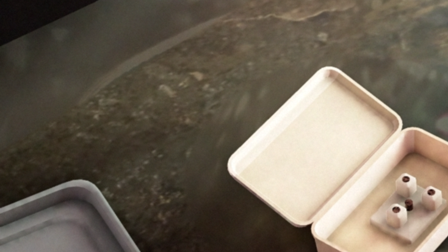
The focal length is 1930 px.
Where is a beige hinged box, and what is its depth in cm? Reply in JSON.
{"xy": [357, 208], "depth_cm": 112.3}
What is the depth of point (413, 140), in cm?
114.3
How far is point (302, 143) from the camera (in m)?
1.126
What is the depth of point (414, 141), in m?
1.144
